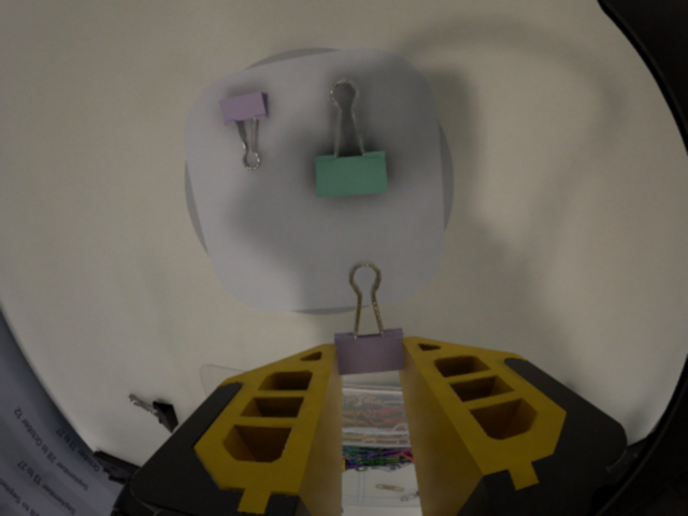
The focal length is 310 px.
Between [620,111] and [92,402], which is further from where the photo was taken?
[92,402]

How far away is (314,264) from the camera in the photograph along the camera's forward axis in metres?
0.15

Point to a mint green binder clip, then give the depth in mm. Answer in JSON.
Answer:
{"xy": [345, 174], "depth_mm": 121}

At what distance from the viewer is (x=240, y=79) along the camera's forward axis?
0.12 metres

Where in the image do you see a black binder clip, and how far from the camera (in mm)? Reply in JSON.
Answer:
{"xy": [166, 416], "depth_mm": 193}

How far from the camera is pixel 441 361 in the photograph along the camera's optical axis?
0.228ft

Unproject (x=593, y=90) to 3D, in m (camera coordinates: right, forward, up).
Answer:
(0.125, 0.102, 0.084)

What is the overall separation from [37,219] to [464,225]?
28.8 cm

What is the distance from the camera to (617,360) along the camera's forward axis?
0.538ft

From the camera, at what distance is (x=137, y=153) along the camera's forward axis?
13.0cm

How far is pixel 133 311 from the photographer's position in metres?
0.17

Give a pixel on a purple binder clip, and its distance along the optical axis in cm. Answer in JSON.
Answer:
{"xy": [357, 361], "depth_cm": 8.5}

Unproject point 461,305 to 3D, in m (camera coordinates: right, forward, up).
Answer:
(0.061, 0.151, -0.025)

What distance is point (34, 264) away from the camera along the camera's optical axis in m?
0.17

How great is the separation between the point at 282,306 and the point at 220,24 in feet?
0.47

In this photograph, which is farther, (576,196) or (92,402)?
(92,402)

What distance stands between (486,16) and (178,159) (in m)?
0.16

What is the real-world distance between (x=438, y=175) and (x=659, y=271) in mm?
185

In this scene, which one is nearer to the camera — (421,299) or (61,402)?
(421,299)

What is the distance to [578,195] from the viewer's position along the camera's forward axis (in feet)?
0.41
